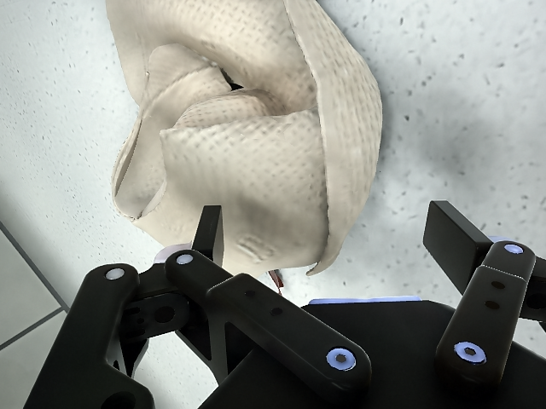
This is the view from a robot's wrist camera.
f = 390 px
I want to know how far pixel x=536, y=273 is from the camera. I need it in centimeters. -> 11.4 cm.
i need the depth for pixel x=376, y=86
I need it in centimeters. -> 17.6 cm.
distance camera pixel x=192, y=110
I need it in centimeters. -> 19.6 cm.
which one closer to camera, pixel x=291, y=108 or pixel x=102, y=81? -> Pixel x=291, y=108.
